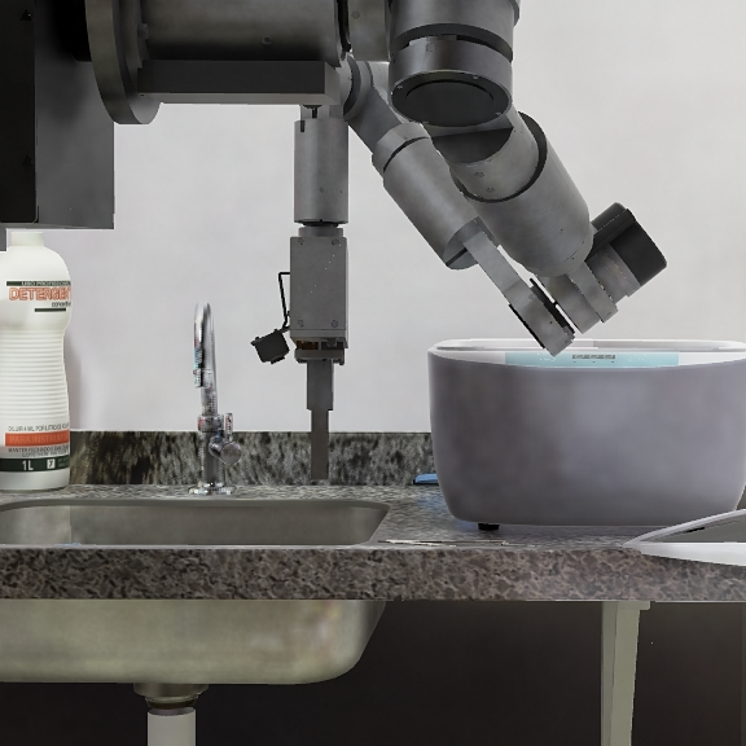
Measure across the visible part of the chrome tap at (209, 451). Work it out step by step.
True span ≈ 8.0 cm
Opposite edges: (207, 415), (212, 495)
Span in pixels = √((212 - 207)² + (495 - 415)²) = 80 px
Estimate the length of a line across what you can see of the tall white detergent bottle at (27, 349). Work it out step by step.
True span ≈ 24.7 cm
Opposite edges: (27, 246), (27, 493)
Span in pixels = 493 - 246 = 247 px
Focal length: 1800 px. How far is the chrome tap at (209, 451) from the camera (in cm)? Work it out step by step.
Distance from the camera = focal length · true span / span in pixels = 1800 · 8.0 / 80 = 180.0 cm
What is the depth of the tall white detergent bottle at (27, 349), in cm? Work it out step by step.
Distance from the camera = focal length · true span / span in pixels = 1800 · 24.7 / 247 = 180.0 cm
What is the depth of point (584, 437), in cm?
151.0
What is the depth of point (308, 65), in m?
1.054
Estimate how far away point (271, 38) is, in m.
1.059
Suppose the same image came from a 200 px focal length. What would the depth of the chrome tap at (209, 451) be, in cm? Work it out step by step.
Distance from the camera = focal length · true span / span in pixels = 200 · 8.0 / 80 = 20.0 cm
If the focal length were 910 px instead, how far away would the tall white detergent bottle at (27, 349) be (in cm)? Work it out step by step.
Distance from the camera = focal length · true span / span in pixels = 910 · 24.7 / 247 = 91.0 cm
